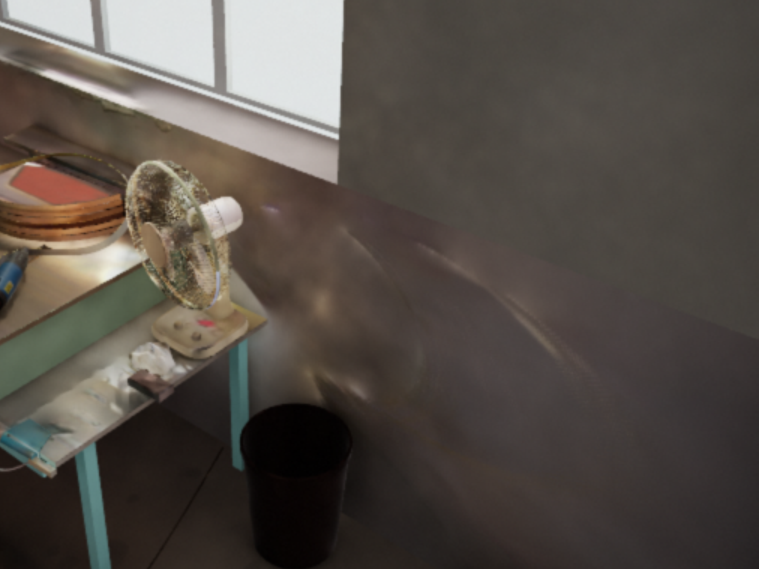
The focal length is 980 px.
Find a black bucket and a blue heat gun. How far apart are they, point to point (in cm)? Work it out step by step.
Black bucket: at (305, 503), depth ~ 272.8 cm
Blue heat gun: at (3, 279), depth ~ 262.5 cm
Gap across the image ~ 102.2 cm
Depth gap = 272.8 - 262.5 = 10.3 cm
Distance = sqrt(gap across the image**2 + depth gap**2) = sqrt(102.2**2 + 10.3**2) = 102.7 cm
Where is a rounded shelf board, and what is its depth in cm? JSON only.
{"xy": [33, 194], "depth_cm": 293.6}
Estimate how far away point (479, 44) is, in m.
2.099
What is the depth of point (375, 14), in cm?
224.0
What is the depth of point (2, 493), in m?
3.156
